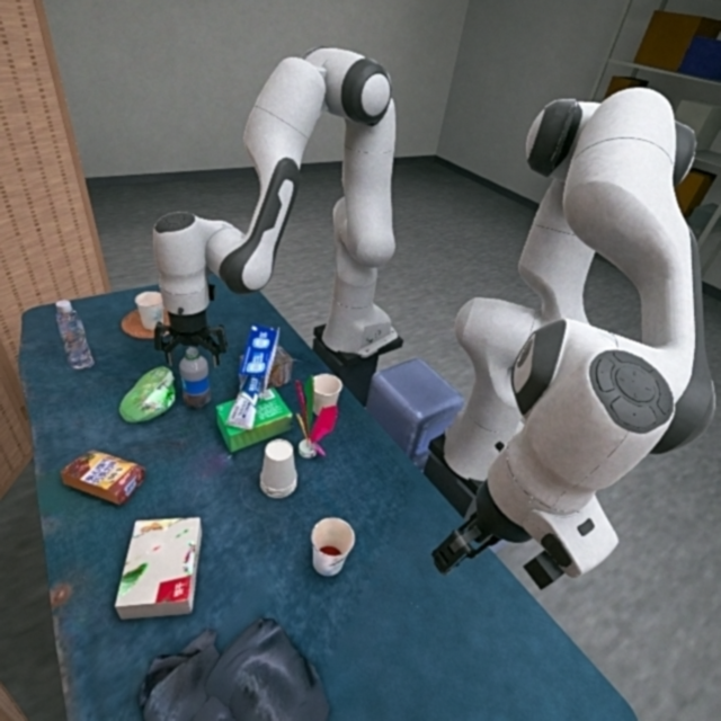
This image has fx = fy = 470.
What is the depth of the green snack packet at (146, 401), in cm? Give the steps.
Actual size ≈ 14.3 cm
Edges: (127, 421), (172, 376)
Apparent size = √((172 - 127)² + (421 - 376)²) = 64 px
Depth = focal length × actual size / apparent size = 470 × 14.3 / 64 = 105.0 cm
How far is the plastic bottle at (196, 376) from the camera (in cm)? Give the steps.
Actual size ≈ 5.7 cm
Edges: (181, 378), (208, 376)
Apparent size = √((208 - 181)² + (378 - 376)²) = 27 px
Depth = focal length × actual size / apparent size = 470 × 5.7 / 27 = 99.2 cm
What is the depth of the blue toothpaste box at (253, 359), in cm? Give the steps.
Actual size ≈ 6.8 cm
Edges: (243, 357), (271, 363)
Apparent size = √((271 - 243)² + (363 - 357)²) = 29 px
Depth = focal length × actual size / apparent size = 470 × 6.8 / 29 = 110.2 cm
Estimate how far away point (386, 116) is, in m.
0.963
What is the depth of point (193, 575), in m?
0.774
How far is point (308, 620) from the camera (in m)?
0.774
